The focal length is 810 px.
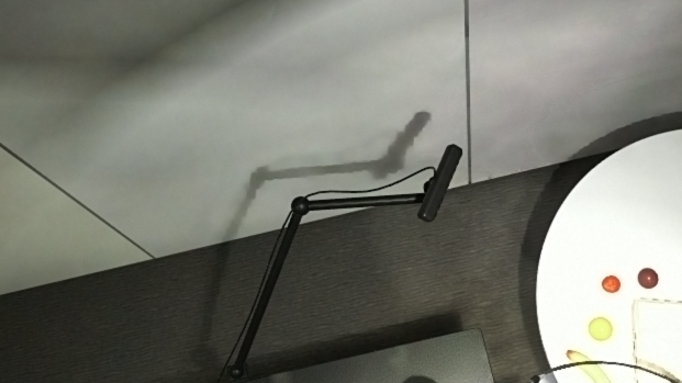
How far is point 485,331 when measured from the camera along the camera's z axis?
2844mm

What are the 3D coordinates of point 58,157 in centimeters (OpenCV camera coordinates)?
(-75.9, -9.4, 224.2)

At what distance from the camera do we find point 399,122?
95.71 inches

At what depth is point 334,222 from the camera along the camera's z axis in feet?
10.070

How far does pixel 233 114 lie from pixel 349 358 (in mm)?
715

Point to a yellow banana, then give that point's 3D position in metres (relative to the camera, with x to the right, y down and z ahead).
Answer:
(593, 370), at (0.632, 0.448, 2.005)

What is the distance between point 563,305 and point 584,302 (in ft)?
0.182

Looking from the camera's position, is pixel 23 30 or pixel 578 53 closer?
pixel 23 30

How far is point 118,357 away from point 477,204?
1.419 metres

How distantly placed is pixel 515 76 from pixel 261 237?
1237mm

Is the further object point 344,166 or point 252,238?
point 252,238

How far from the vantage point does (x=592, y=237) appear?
7.083 feet

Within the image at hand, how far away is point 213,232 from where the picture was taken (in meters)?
2.980

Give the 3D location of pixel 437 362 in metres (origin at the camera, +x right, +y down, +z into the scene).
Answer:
(0.247, 0.435, 2.066)

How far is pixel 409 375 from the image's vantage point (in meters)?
2.064

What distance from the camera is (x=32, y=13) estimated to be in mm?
1661

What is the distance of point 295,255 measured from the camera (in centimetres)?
304.7

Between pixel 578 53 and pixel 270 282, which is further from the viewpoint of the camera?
pixel 578 53
